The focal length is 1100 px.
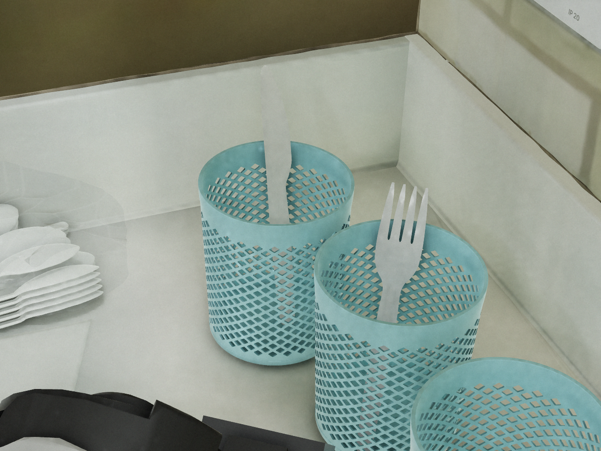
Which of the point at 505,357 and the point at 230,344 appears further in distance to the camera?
the point at 230,344

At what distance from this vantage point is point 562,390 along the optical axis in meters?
0.521

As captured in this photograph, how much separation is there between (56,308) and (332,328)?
0.210m

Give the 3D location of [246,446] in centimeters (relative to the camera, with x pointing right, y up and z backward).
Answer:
(-1.7, -7.1, -35.5)

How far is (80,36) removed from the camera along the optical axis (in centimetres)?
72.4

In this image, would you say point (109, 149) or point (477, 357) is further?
point (109, 149)

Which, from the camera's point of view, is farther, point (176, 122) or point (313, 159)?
point (176, 122)

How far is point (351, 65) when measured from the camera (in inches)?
31.61

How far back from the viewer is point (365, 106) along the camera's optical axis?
2.719 feet

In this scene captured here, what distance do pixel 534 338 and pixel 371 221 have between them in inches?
6.34

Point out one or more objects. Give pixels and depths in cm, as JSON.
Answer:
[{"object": "blue cup", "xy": [581, 406], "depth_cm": 51.5}, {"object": "white fork", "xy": [405, 259], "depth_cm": 61.3}]

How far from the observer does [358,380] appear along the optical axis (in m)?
0.575

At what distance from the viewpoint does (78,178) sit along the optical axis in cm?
76.8

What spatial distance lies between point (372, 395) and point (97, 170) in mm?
293

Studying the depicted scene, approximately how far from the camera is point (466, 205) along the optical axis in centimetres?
77.9

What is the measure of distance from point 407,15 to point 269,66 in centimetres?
11.5

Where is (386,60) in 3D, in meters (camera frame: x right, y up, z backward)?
(0.063, 0.122, -0.812)

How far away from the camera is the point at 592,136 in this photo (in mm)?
642
